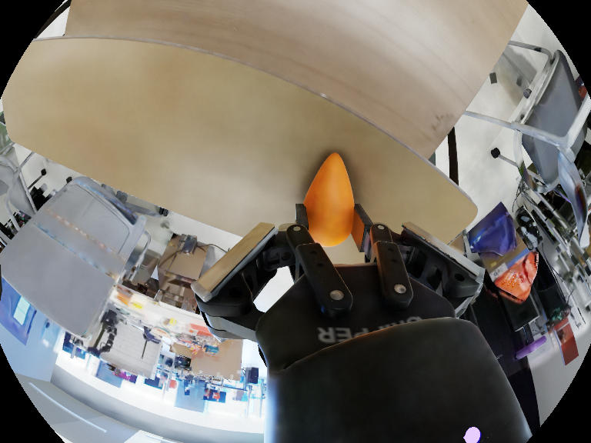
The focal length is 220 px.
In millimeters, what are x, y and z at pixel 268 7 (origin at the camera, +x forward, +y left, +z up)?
(157, 29, 232)

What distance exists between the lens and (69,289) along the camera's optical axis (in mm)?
439

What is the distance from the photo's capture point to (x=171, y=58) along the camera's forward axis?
98 millimetres

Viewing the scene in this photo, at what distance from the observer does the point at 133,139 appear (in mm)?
138

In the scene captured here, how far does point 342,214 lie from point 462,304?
0.096 metres

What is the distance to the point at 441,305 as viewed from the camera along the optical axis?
7.3 cm

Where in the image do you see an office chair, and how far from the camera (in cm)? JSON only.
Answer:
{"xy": [62, 284], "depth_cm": 42.1}

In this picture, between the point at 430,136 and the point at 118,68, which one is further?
the point at 430,136

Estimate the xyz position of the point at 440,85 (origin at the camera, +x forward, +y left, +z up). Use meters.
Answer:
(0.202, -0.186, 0.174)

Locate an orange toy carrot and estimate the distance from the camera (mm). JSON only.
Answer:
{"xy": [320, 198], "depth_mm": 148}

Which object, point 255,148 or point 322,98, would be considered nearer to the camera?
point 322,98

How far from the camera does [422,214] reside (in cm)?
18.2

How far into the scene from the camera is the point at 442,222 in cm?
18.8

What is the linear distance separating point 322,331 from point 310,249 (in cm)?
4.0

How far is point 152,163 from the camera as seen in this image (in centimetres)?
15.4

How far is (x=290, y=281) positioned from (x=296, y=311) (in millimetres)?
1762

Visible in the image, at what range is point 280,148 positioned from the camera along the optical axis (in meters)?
0.147

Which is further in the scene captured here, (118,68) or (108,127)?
(108,127)

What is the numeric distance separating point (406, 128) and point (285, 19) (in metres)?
0.202
